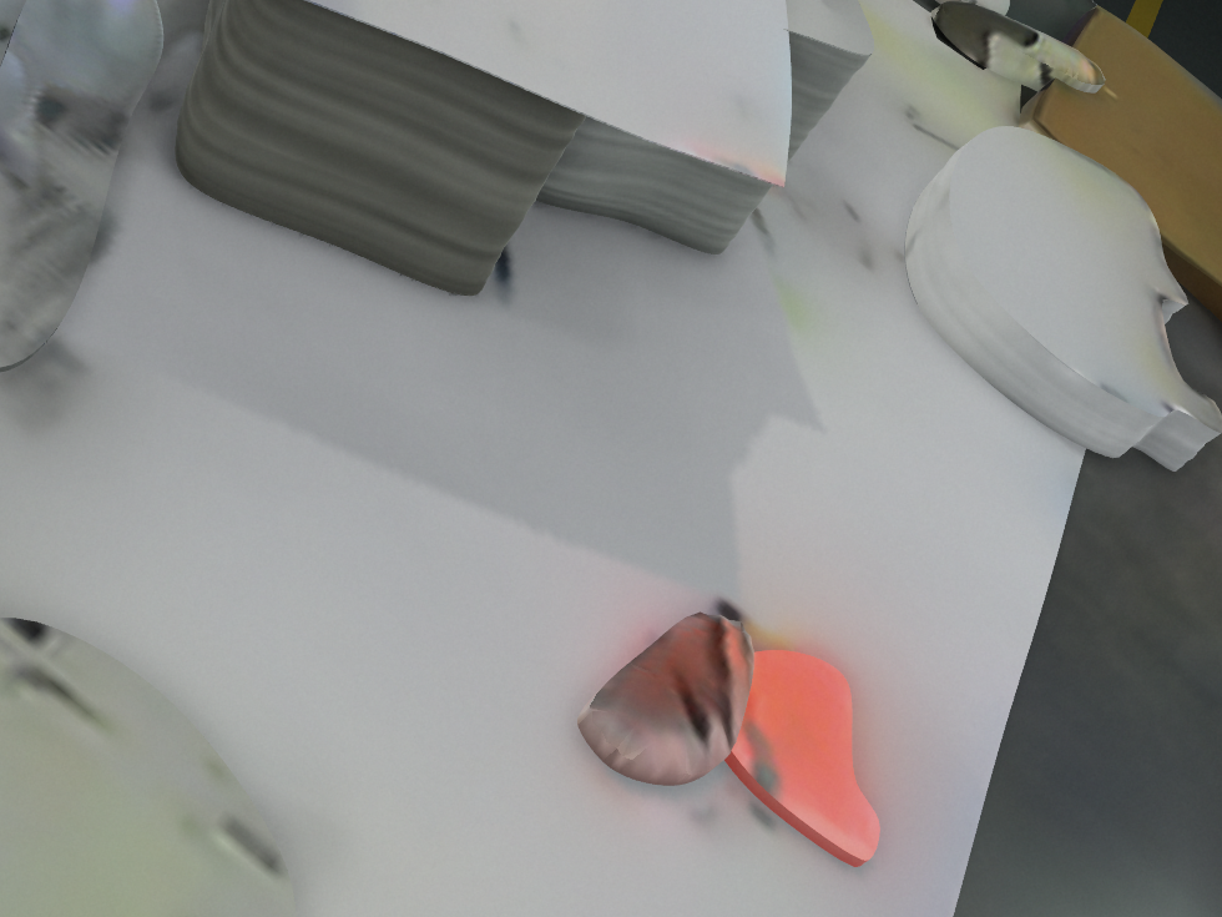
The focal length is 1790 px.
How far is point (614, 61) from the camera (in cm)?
67.4
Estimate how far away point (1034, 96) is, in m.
1.258
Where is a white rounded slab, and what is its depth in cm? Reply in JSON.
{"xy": [1036, 288], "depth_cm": 97.6}
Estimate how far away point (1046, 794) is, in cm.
75.6
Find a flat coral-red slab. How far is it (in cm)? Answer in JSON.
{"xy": [772, 746], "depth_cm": 65.8}
